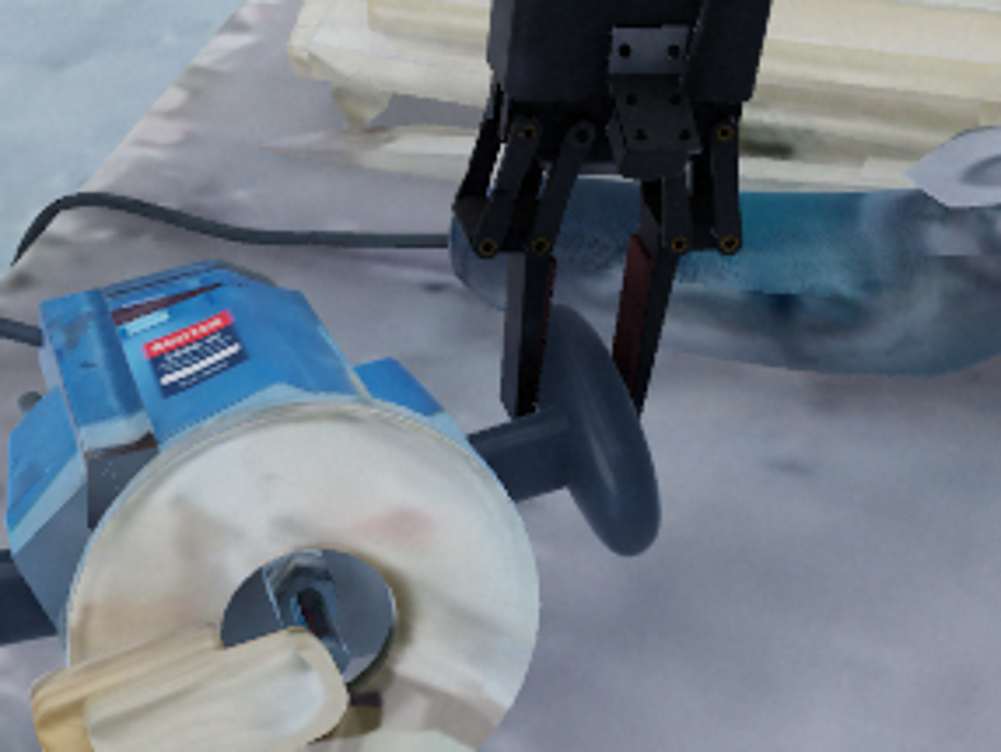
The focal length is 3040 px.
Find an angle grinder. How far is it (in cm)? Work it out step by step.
Pixel: (841, 309)
Endpoints: (934, 151), (961, 370)
Size in the image = √((961 − 934)² + (370 − 151)²) = 221 px
Physical size ≈ 9.2 cm
Depth = focal length × physical size ÷ size in the image = 3040 × 9.2 ÷ 221 = 126.6 cm
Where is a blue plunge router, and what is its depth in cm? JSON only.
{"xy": [299, 554], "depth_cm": 105.6}
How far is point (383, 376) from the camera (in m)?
1.156
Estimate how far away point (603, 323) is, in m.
1.290
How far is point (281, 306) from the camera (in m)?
1.184
